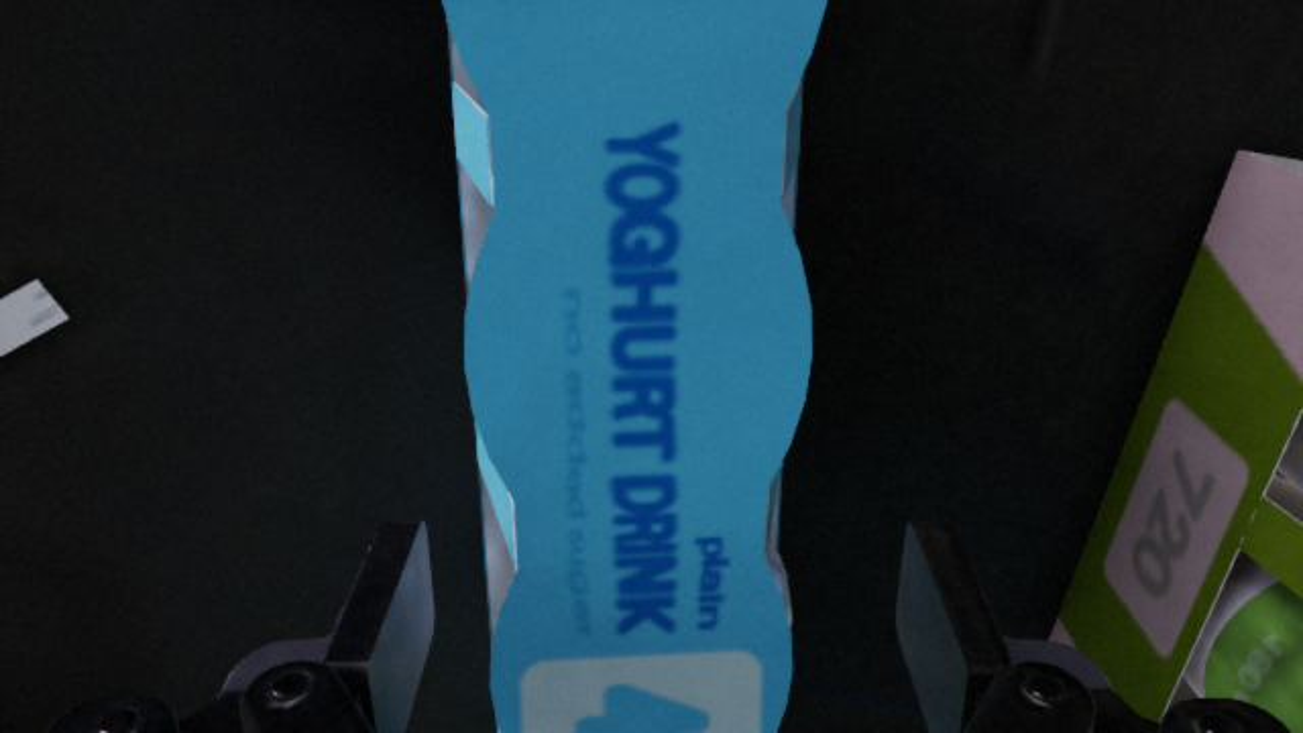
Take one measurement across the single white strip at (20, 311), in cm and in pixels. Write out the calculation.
Physical size ≈ 1.3 cm
Opposite edges: (10, 293), (35, 337)
Size in the image = √((35 − 10)² + (337 − 293)²) = 51 px
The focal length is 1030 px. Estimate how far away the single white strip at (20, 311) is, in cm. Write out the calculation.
Distance = focal length × physical size / size in the image = 1030 × 1.3 / 51 = 26.3 cm
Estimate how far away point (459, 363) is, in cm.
27.5
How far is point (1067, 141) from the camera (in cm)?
25.1
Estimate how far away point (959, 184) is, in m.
0.256
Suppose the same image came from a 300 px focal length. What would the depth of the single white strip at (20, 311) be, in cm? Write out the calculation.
Distance = focal length × physical size / size in the image = 300 × 1.3 / 51 = 7.6 cm
